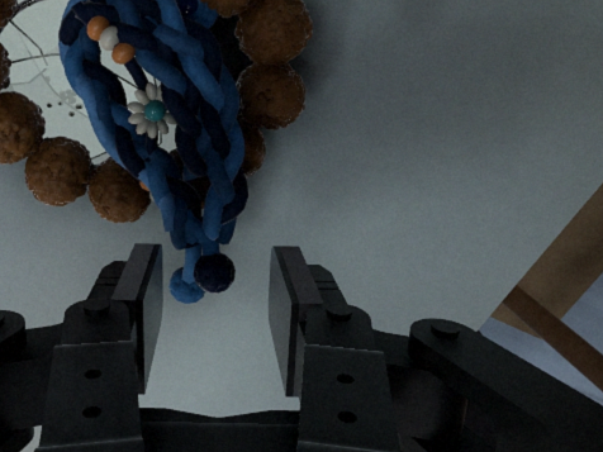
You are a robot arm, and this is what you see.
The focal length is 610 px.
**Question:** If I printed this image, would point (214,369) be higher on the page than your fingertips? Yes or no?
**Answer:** no

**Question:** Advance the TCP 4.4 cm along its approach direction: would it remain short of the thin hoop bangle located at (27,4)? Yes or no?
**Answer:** no

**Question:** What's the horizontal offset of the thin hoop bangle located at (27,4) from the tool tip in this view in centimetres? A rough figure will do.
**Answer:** left by 5 cm

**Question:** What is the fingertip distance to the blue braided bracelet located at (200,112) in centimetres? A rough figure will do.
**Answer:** about 5 cm

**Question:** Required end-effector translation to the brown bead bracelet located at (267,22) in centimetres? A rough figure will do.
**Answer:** right by 1 cm, up by 6 cm and forward by 2 cm

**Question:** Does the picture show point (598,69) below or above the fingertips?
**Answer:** above

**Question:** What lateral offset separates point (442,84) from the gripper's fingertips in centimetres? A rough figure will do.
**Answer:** right by 7 cm

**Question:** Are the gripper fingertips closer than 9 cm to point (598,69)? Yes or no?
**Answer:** no

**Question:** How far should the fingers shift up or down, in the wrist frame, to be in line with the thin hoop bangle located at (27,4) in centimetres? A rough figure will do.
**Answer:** up by 7 cm

